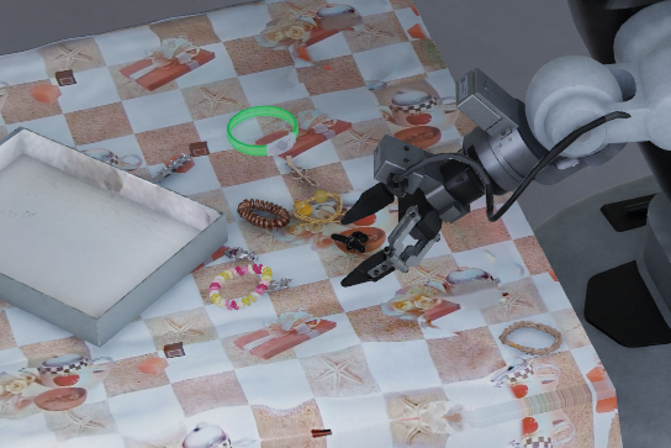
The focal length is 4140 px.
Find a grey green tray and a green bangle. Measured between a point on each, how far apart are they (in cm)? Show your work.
Grey green tray: pixel (14, 236), depth ≈ 451.4 cm
Green bangle: pixel (269, 149), depth ≈ 458.0 cm
Offset in the image plane ≈ 29.9 cm
Depth offset = 458.0 − 451.4 = 6.6 cm
Straight-line distance = √(offset in the image plane² + depth offset²) = √(29.9² + 6.6²) = 30.6 cm
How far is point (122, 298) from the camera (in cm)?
435.4
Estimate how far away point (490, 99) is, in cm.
400.1
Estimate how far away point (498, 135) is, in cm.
402.1
